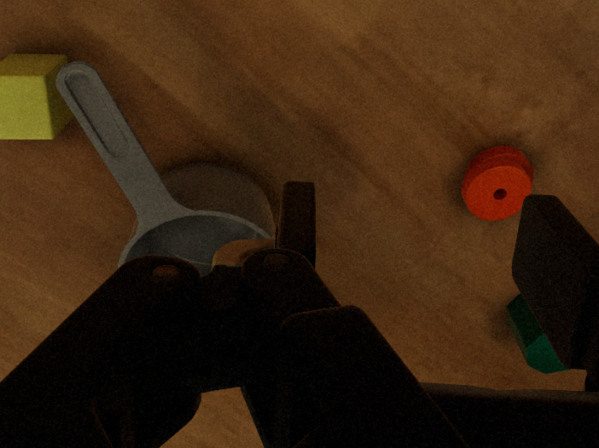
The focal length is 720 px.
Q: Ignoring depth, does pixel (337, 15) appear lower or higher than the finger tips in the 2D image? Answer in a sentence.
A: Pixel (337, 15) is higher in the 2D image.
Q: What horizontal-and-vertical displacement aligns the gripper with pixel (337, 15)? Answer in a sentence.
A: Move 8 mm to the left and 14 mm up.
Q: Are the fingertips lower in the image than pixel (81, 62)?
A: Yes.
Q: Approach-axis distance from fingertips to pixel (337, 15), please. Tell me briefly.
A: Looks like 206 mm.
